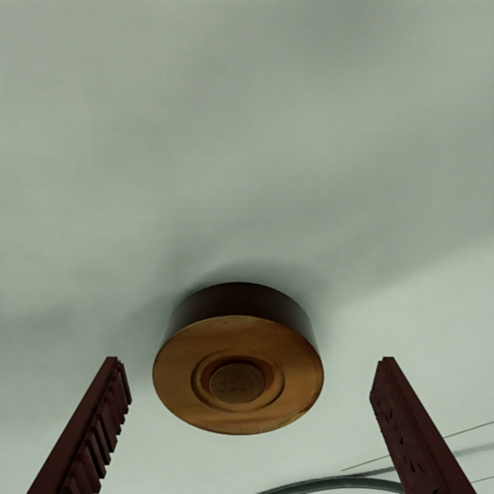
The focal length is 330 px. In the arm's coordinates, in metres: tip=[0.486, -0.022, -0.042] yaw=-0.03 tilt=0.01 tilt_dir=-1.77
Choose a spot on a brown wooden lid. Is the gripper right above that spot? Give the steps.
Brown wooden lid: at (228, 341)
Spot straight below the gripper: (249, 342)
Error right in the image ≈ -0.009 m
Error up in the image ≈ 0.001 m
Image right, in the arm's axes = (cos(yaw), sin(yaw)) = (cos(-0.03), sin(-0.03)) = (1.000, -0.030)
Image up, in the arm's axes = (-sin(yaw), cos(yaw)) = (0.030, 1.000)
Move = error right · image right + error up · image up = -0.009 · (1.000, -0.030) + 0.001 · (0.030, 1.000) = (-0.009, 0.001) m
New position = tip + move = (0.486, -0.022) + (-0.009, 0.001) = (0.477, -0.021) m
Distance to move = √((-0.009)² + 0.001²) = 0.009 m
Lined up (within 0.02 m)? 0.009 < 0.02, so yes
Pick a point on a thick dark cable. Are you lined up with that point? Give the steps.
Thick dark cable: at (377, 482)
Spot straight below the gripper: (249, 342)
Error right in the image ≈ 0.091 m
Error up in the image ≈ -0.149 m
Image right, in the arm's axes = (cos(yaw), sin(yaw)) = (cos(-0.03), sin(-0.03)) = (1.000, -0.030)
Image up, in the arm's axes = (-sin(yaw), cos(yaw)) = (0.030, 1.000)
Move = error right · image right + error up · image up = 0.091 · (1.000, -0.030) + (-0.149) · (0.030, 1.000) = (0.087, -0.152) m
New position = tip + move = (0.486, -0.022) + (0.087, -0.152) = (0.573, -0.174) m
Distance to move = √(0.087² + (-0.152)²) = 0.175 m
Lined up (within 0.02 m)? 0.175 ≥ 0.02, so no
